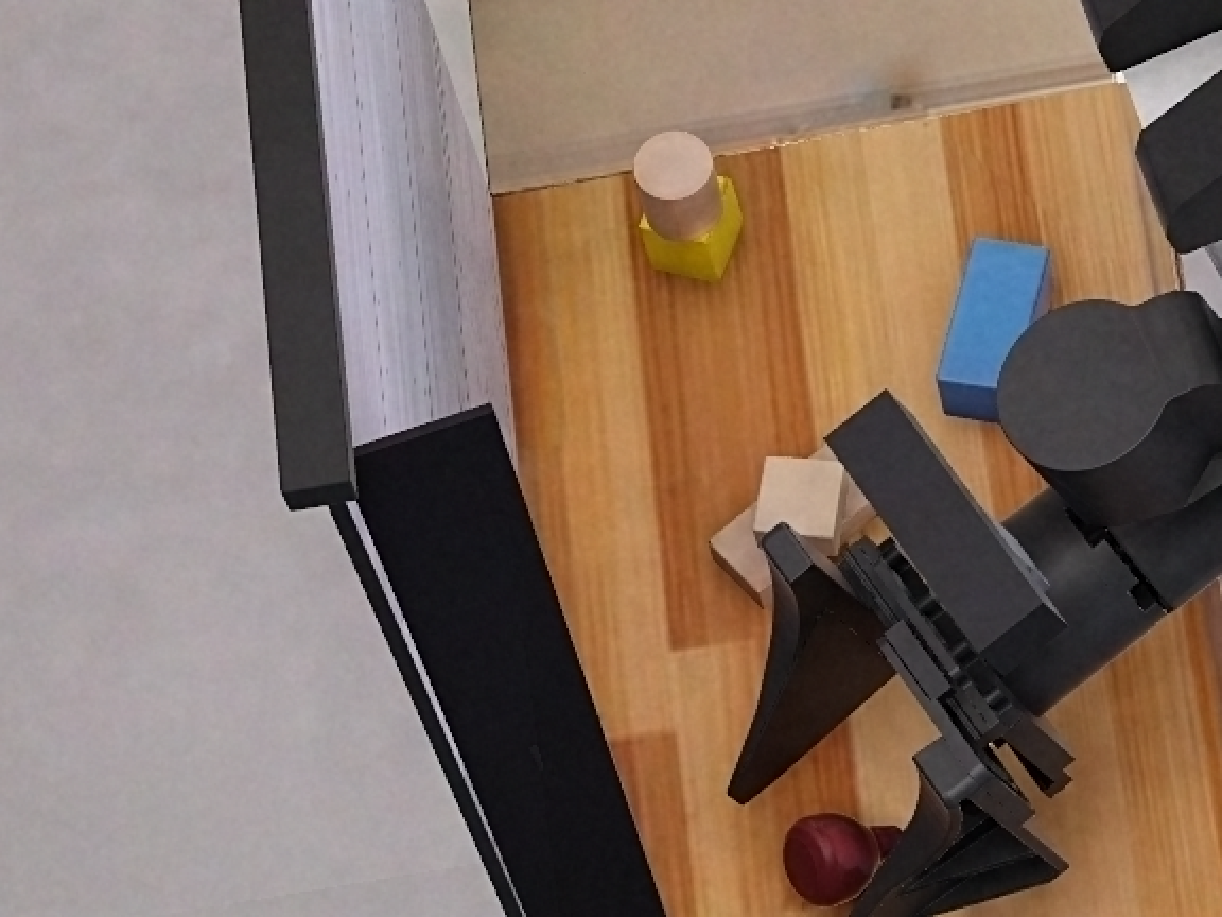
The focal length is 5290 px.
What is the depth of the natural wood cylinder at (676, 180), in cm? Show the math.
Real size ≈ 4.0 cm
Edges: (664, 132), (692, 239)
Size in pixels = √((692 - 664)² + (239 - 132)²) = 111 px
Depth = focal length × real size / size in pixels = 5290 × 4.0 / 111 = 190.6 cm
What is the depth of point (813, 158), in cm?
191.7
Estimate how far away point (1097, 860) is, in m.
1.77
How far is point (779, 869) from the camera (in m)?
1.79
